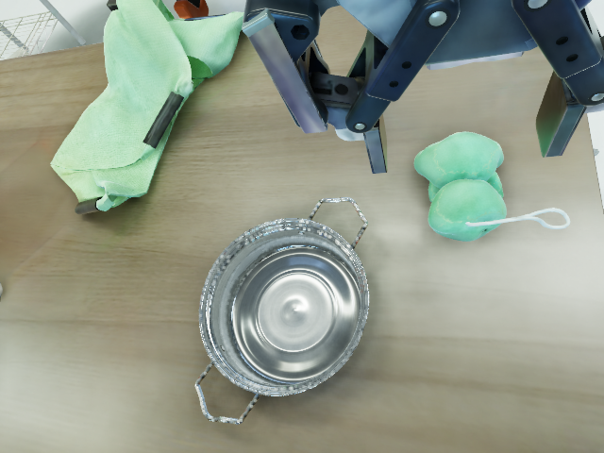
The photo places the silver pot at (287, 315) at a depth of 254mm.
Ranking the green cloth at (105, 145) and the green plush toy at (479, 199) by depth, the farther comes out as the green cloth.
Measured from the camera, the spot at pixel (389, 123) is 292mm away.
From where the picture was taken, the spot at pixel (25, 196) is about 374mm away.
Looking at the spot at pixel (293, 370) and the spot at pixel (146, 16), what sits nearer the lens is the spot at pixel (293, 370).
